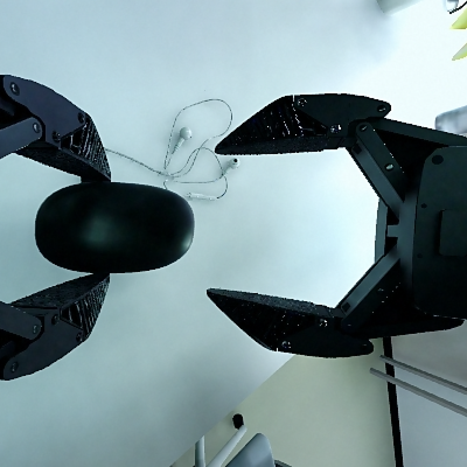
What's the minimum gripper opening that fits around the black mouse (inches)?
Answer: 2.4 inches
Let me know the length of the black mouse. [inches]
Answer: 4.0 inches
